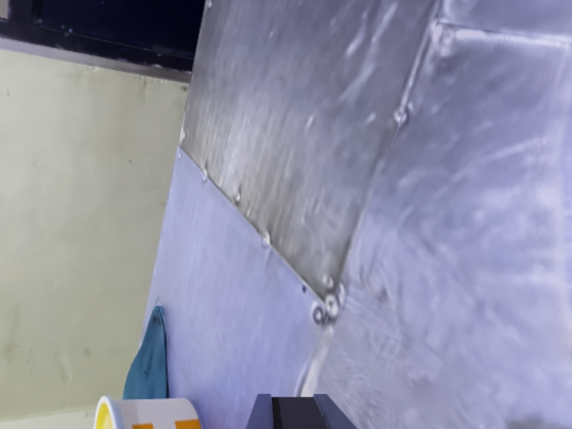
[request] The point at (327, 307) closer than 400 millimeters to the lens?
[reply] yes
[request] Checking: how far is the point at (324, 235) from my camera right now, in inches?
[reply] 12.6 inches
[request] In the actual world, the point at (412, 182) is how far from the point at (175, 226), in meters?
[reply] 0.383 meters
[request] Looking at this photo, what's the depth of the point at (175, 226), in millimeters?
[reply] 580 millimeters
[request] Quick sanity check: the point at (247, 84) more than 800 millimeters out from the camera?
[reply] no
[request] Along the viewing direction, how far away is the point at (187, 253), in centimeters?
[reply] 54.0 centimeters
